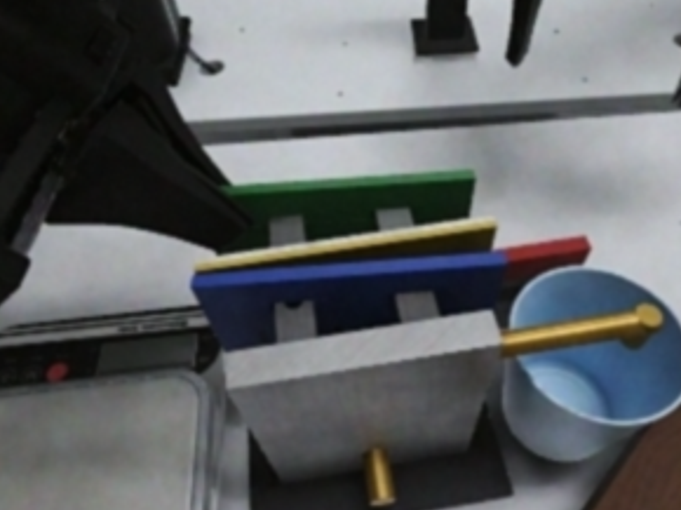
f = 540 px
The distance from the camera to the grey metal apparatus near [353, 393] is 7.9 inches.
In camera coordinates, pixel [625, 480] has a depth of 9.0 inches.
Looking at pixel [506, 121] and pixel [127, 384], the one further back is pixel [506, 121].
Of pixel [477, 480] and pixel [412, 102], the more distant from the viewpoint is pixel [412, 102].
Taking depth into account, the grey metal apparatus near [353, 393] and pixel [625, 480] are 5.1 inches apart.
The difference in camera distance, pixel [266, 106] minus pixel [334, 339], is 11.6 inches.
